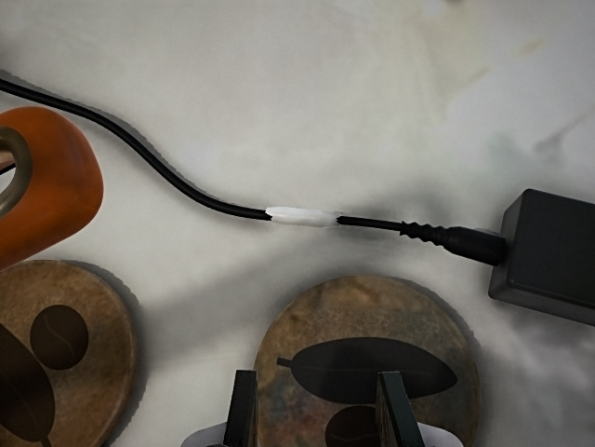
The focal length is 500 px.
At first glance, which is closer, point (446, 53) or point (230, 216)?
point (230, 216)

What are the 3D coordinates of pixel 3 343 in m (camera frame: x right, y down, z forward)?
(-0.134, 0.054, 0.228)

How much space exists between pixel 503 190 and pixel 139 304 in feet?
0.614

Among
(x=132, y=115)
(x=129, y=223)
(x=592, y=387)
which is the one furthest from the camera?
(x=132, y=115)

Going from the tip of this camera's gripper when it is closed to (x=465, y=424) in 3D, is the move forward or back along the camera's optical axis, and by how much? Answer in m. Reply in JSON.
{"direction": "forward", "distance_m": 0.032}

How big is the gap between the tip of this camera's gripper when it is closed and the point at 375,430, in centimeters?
5.0

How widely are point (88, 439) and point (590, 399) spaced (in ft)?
0.709

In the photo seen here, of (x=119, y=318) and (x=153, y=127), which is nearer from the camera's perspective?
(x=119, y=318)

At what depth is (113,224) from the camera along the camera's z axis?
0.837 ft

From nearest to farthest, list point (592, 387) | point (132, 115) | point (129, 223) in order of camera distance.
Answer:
point (592, 387) < point (129, 223) < point (132, 115)

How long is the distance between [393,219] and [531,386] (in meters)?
0.096

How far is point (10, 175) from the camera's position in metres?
0.267

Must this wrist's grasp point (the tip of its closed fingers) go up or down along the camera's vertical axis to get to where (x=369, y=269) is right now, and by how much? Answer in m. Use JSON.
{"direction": "up", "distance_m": 0.036}

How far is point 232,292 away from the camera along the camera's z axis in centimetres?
24.1

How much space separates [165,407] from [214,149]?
12.9 cm

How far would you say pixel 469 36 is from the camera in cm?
28.2

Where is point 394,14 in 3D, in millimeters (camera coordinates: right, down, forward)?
(56, -120, 289)

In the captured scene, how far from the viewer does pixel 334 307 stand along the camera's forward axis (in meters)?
0.226

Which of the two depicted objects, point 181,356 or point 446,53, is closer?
point 181,356

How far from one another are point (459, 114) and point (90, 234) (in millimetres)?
201

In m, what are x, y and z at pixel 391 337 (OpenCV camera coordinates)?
(0.041, 0.050, 0.221)

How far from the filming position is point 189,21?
295 mm

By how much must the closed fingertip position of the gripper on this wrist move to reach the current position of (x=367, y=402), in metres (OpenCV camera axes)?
(0.023, 0.017, 0.037)

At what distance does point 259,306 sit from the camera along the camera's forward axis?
238 millimetres

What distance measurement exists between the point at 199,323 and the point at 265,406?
5.0 cm

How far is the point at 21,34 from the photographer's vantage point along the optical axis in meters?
0.298

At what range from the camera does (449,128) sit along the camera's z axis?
0.263 meters
